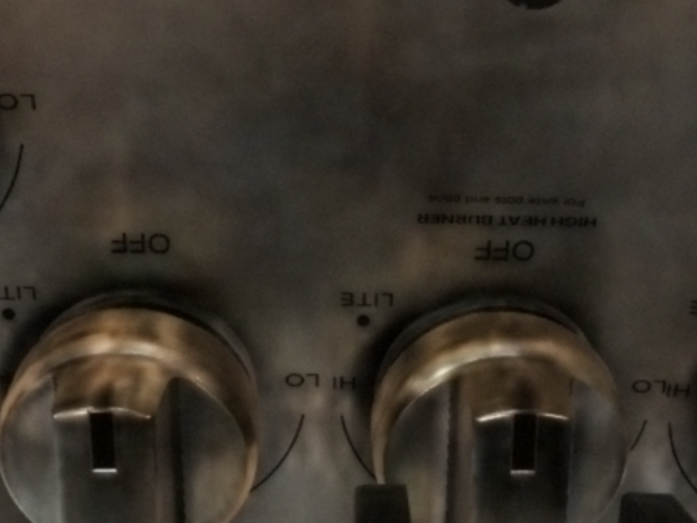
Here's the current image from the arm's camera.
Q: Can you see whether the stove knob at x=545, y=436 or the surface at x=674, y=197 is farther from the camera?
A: The surface at x=674, y=197
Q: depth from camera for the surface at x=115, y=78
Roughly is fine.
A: 7 inches
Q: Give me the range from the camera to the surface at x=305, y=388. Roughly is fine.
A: 8 inches
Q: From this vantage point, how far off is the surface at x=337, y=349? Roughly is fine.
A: 8 inches
